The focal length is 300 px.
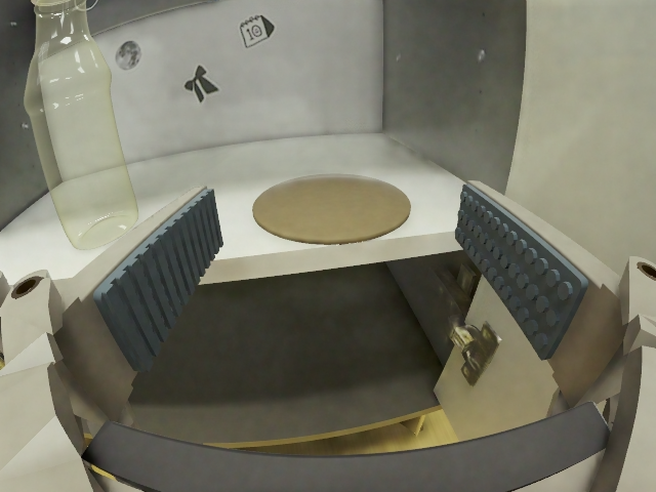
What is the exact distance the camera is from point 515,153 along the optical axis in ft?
0.431

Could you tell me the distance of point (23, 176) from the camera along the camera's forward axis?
0.229 m

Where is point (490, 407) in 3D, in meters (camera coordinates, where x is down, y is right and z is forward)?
(0.117, 0.118, 0.170)

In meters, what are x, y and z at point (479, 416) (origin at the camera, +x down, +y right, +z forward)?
(0.133, 0.118, 0.183)

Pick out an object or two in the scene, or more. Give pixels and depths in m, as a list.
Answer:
- round brown coaster (301, 210): 0.171 m
- clear bottle (104, 211): 0.142 m

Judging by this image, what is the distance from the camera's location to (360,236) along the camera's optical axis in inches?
5.68

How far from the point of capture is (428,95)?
0.248 meters

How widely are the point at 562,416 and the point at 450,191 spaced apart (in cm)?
20.7

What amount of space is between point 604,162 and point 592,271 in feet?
0.289

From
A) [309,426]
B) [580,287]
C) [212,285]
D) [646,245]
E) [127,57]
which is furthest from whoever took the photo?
[212,285]

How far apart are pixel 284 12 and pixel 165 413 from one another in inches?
18.66

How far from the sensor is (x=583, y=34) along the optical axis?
66 mm

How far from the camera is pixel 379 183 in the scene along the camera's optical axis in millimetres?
205

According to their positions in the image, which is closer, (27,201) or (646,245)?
(646,245)

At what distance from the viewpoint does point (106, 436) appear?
0.053 feet

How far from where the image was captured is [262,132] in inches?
14.24

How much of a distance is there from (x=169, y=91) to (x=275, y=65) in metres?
0.140
